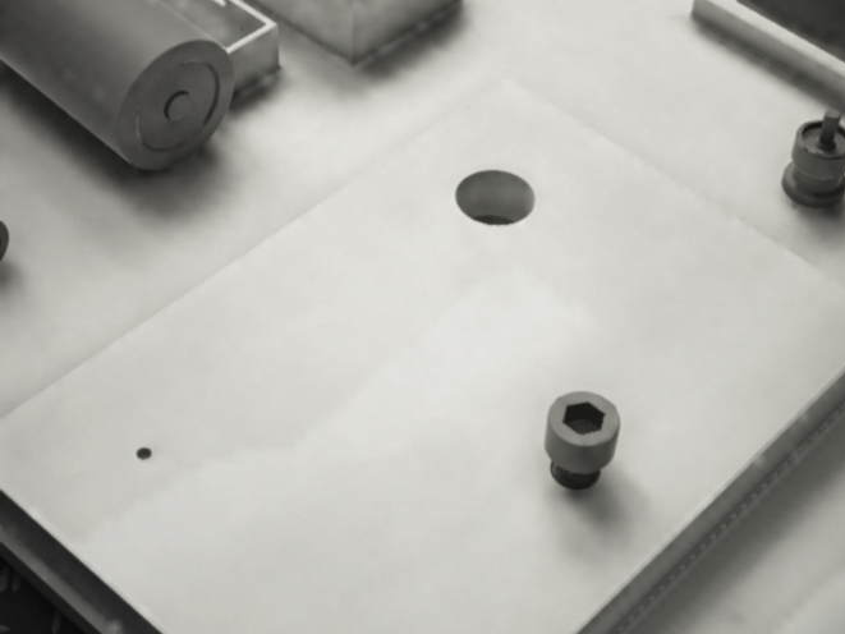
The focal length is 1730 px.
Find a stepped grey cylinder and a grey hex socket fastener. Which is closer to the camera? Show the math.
Stepped grey cylinder: pixel (826, 168), depth ≈ 38.1 cm
Grey hex socket fastener: pixel (586, 417), depth ≈ 31.2 cm
Comparison: 31.2 < 38.1
Answer: grey hex socket fastener
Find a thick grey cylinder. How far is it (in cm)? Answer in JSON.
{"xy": [148, 76], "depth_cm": 36.2}
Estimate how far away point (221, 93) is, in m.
0.382
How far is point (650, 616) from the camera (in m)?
0.312
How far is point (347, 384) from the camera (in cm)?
32.7
